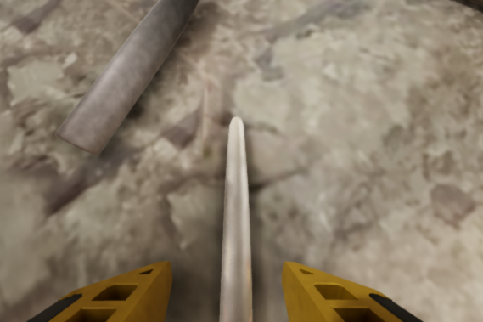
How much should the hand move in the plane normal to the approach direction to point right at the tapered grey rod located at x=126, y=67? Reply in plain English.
Aligning the claw with the tapered grey rod located at x=126, y=67 in the gripper's frame takes 6.0 centimeters left and 9.8 centimeters up.

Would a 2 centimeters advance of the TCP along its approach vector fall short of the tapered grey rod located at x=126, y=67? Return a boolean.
True

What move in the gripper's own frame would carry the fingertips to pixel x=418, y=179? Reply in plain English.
12.0 centimeters right, 3.4 centimeters up and 3.7 centimeters forward, gripper frame.

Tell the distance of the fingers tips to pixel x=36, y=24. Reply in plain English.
It's 23.3 centimeters.

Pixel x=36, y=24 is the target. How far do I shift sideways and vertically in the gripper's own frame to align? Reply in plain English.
To line the gripper up with pixel x=36, y=24 in its own frame, it should move 15.2 centimeters left and 13.9 centimeters up.

